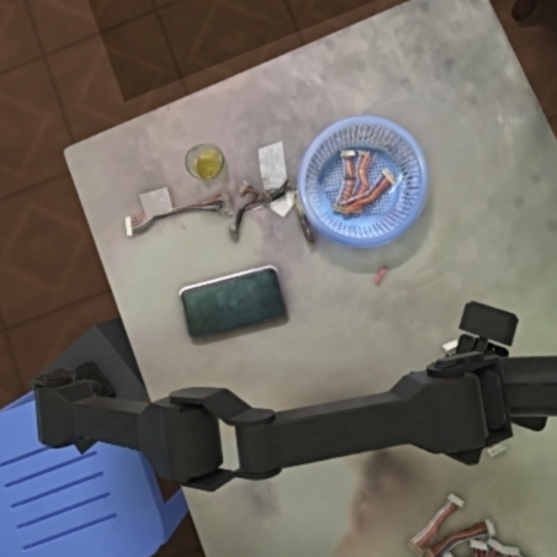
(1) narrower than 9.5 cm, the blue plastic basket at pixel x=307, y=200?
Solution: no
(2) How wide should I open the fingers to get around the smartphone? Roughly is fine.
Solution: 8 cm
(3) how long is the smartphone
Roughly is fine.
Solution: 16 cm
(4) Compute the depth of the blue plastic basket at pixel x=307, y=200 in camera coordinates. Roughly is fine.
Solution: 76 cm
